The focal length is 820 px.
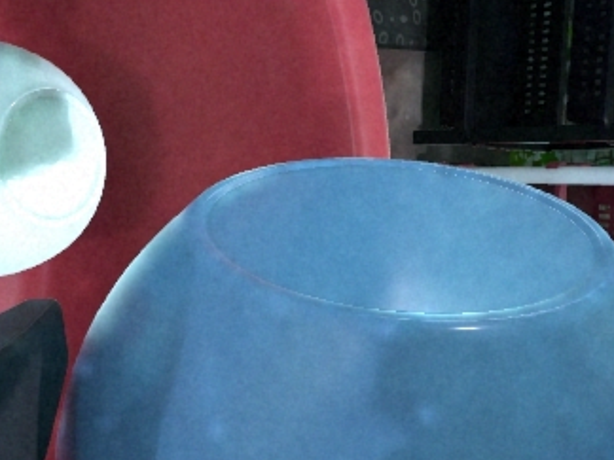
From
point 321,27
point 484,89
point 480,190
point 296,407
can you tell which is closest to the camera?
point 296,407

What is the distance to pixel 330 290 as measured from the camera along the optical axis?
0.089m

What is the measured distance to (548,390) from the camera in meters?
0.083

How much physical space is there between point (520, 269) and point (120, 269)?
246 mm

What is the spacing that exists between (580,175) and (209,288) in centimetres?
122.6

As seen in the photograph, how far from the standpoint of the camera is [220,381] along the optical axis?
85 mm

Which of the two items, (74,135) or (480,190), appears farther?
(74,135)

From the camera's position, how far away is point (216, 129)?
0.939 feet

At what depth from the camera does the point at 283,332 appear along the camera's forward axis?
0.085 metres

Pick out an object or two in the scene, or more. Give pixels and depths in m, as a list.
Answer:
- black rack [605,40]: 1.214 m

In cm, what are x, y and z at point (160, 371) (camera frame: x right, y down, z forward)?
(-1.6, 1.6, 9.0)

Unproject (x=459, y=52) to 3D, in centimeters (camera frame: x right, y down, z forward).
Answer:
(26.3, -30.7, 144.4)

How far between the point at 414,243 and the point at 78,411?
0.154 feet

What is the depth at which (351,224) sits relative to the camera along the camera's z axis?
10.8 centimetres

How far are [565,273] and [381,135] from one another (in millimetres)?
169

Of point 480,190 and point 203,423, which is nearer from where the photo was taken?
point 203,423

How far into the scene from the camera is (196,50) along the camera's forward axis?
279 mm

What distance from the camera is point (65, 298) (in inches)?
13.21
